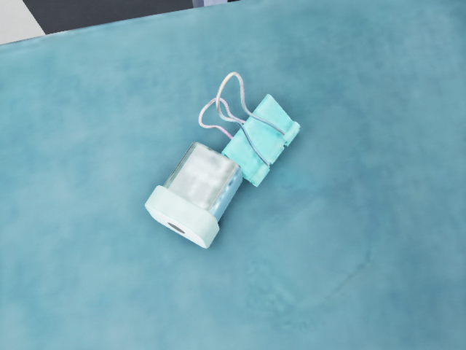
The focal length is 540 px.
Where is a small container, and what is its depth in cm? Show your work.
Pixel: (202, 185)
Endpoints: (179, 161), (232, 196)
Span in the image = sqrt((232 - 179)^2 + (196 - 161)^2) = 64 px
Physical span: about 2.5 cm
Distance = focal length * physical span / span in the image = 540 * 2.5 / 64 = 21.1 cm
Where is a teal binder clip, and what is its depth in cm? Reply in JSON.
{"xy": [262, 146], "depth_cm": 21.9}
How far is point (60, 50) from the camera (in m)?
0.251
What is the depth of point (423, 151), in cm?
22.2
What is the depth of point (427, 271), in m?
0.206
